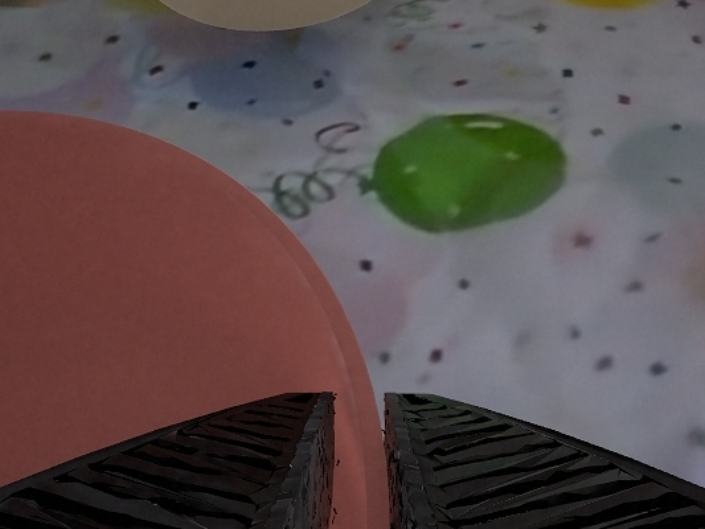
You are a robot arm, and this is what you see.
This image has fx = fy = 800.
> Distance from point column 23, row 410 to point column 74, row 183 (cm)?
4.7
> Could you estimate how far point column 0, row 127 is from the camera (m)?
0.106
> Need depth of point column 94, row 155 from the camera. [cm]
10.7
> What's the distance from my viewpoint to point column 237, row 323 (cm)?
12.7
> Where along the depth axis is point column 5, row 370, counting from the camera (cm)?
14.1
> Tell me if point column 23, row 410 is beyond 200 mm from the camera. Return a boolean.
False
